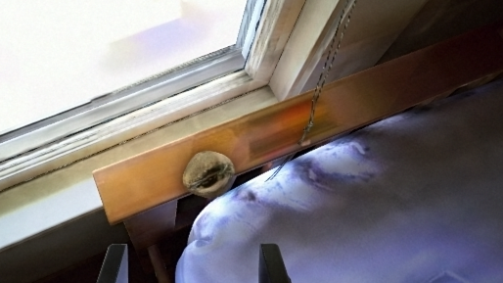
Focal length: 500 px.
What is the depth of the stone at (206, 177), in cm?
56.4
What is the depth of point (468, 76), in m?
0.657
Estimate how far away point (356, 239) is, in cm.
67.9
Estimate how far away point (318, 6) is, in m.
0.628
